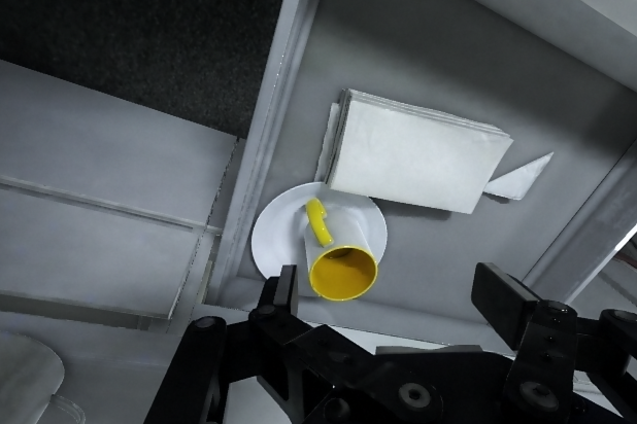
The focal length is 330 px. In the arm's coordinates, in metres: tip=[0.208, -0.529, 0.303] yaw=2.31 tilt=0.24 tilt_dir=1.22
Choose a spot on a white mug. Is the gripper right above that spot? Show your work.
White mug: pixel (347, 275)
Spot straight below the gripper: (320, 136)
Gap right in the picture ~ 0.030 m
Gap up in the picture ~ -0.172 m
Picture right, in the arm's axes = (cos(yaw), sin(yaw)) = (cos(2.31), sin(2.31)) = (-0.674, 0.739)
Picture up, in the arm's axes = (-sin(yaw), cos(yaw)) = (-0.739, -0.674)
Move = gap right * picture right + gap up * picture up = 0.030 * (-0.674, 0.739) + (-0.172) * (-0.739, -0.674) = (0.107, 0.138) m
Target = tip + move = (0.208, -0.529) + (0.107, 0.138) = (0.315, -0.391) m
Length of the move = sqrt(0.107**2 + 0.138**2) = 0.175 m
Lined up (within 0.02 m)? 0.175 >= 0.02, so no
